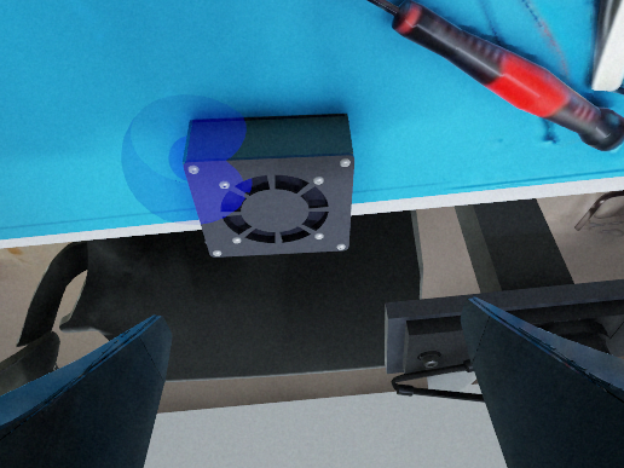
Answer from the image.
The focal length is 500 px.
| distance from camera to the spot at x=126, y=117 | 19.5cm. |
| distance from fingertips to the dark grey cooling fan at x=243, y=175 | 6.5cm. |
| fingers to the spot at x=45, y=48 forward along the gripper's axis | 7.9cm. |
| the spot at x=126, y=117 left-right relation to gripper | Left. |
